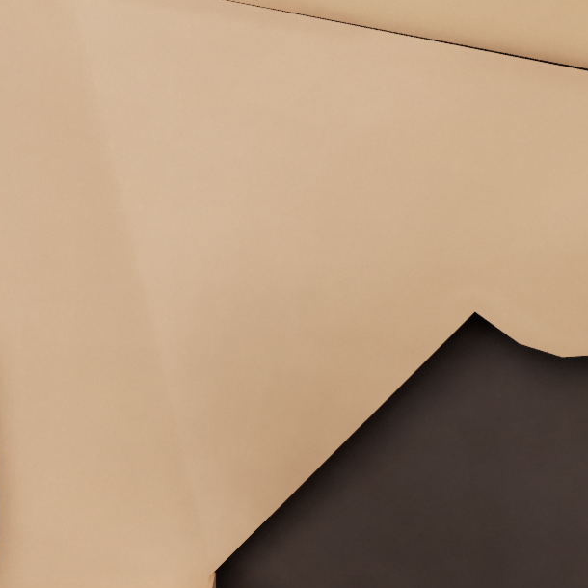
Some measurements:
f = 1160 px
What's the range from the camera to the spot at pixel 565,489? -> 10 centimetres
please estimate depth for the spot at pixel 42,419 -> 10 centimetres
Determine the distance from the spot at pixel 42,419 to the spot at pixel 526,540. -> 4 centimetres
